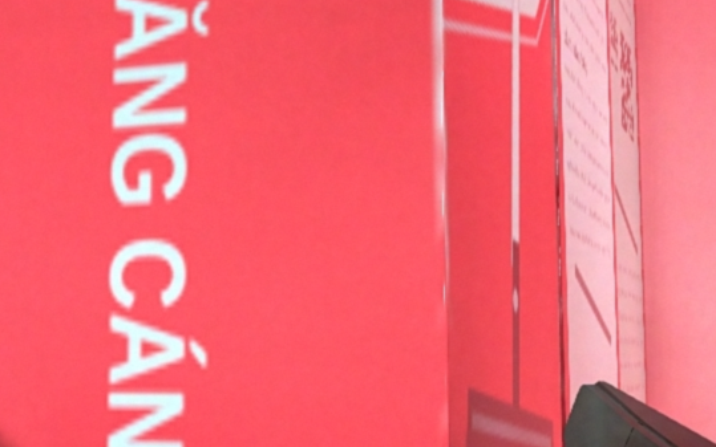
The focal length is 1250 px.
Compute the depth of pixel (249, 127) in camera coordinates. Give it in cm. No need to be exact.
16 centimeters
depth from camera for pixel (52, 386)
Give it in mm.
165 millimeters
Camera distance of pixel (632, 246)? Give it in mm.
350 millimeters
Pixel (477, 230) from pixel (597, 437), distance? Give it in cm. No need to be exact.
3 centimeters
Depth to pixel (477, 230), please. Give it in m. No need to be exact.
0.17 meters
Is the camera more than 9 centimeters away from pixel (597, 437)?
Yep
